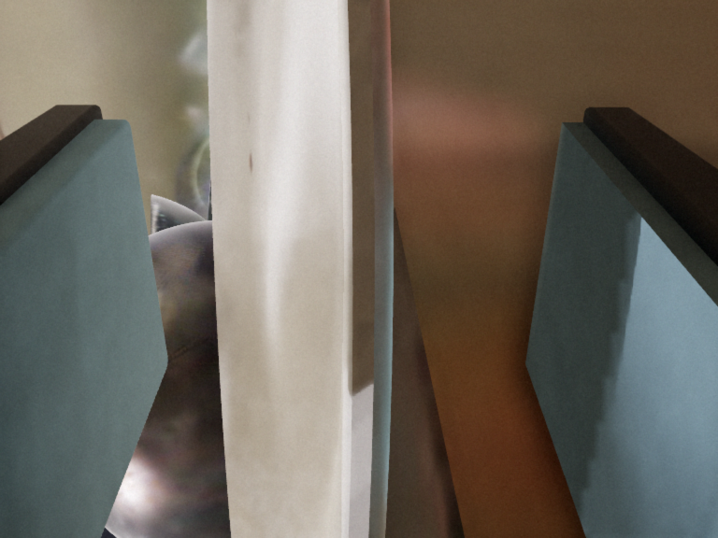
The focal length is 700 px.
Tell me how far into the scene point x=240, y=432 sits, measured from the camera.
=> 0.212 meters.
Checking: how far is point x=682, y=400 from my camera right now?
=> 0.041 meters.
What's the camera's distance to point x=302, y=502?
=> 0.138 meters.
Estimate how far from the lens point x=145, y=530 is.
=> 0.327 meters.
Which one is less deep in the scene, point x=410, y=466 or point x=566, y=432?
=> Point x=566, y=432.
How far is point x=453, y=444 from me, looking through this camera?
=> 0.080 meters.
